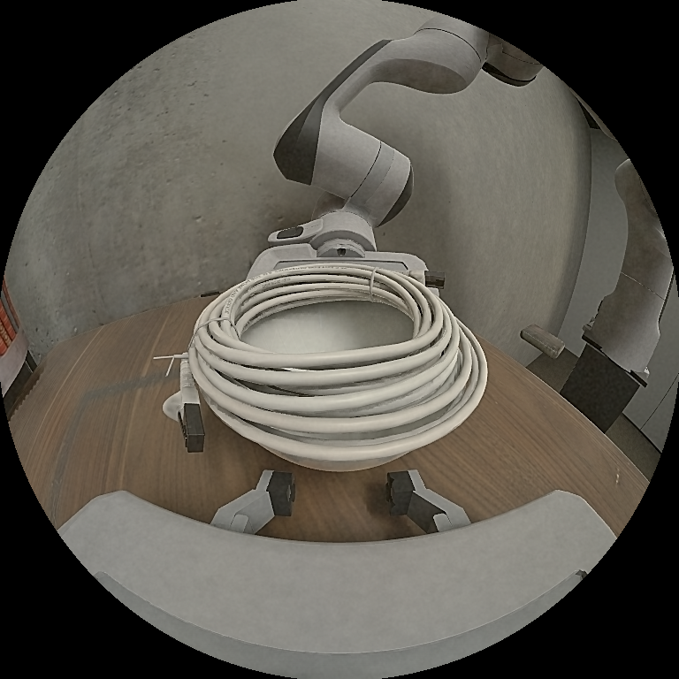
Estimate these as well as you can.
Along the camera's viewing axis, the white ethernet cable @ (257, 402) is 2.6 inches out.
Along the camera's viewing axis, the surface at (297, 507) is 4.2 inches out.
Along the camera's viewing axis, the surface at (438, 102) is 13.0 inches out.
